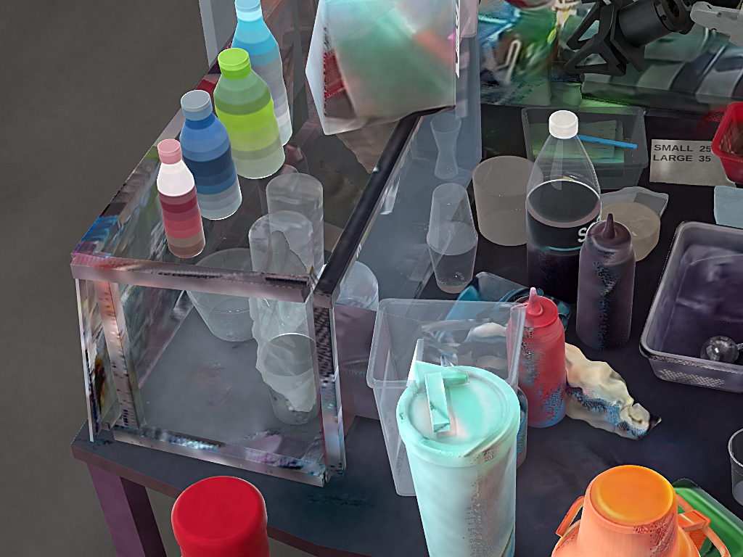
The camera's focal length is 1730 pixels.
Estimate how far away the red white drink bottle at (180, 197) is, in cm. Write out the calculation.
Physical size ≈ 3.8 cm
Edges: (160, 201), (196, 195)
Apparent size = √((196 − 160)² + (201 − 195)²) = 36 px
Distance = focal length × physical size / apparent size = 1730 × 3.8 / 36 = 182.6 cm
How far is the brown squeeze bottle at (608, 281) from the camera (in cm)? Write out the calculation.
Physical size ≈ 6.7 cm
Edges: (578, 280), (634, 283)
Apparent size = √((634 − 578)² + (283 − 280)²) = 56 px
Distance = focal length × physical size / apparent size = 1730 × 6.7 / 56 = 207.0 cm
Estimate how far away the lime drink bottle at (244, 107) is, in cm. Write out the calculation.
Physical size ≈ 15.3 cm
Edges: (225, 50), (267, 176)
Apparent size = √((267 − 225)² + (176 − 50)²) = 133 px
Distance = focal length × physical size / apparent size = 1730 × 15.3 / 133 = 199.0 cm
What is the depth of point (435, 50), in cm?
196.2
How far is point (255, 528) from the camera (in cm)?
176.6
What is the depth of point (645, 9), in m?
2.210
